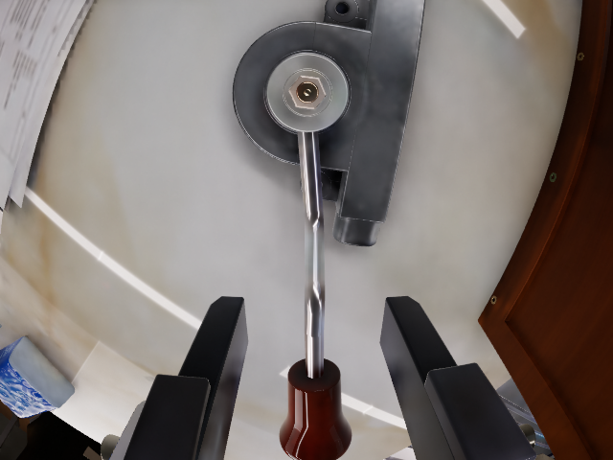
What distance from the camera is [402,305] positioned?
0.263 ft

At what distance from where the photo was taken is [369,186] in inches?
6.24

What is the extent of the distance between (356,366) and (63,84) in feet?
1.009

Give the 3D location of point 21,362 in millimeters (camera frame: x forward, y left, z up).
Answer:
(219, 308, -144)

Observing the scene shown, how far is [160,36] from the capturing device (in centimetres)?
14.4

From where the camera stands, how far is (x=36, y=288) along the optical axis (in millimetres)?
218

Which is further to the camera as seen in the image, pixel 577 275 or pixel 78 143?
pixel 78 143

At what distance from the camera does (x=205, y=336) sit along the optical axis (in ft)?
0.216

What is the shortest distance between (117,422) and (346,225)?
393mm

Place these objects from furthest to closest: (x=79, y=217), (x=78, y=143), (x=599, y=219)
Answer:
(x=79, y=217) > (x=78, y=143) > (x=599, y=219)

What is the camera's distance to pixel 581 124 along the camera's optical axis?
5.47 inches

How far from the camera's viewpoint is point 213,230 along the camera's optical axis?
193 mm

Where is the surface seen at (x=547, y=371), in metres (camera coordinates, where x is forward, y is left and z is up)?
(0.142, -0.150, -0.088)

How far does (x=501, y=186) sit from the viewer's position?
0.180m

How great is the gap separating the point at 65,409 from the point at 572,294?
58.2 centimetres

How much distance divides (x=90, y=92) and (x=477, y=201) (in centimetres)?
26.0
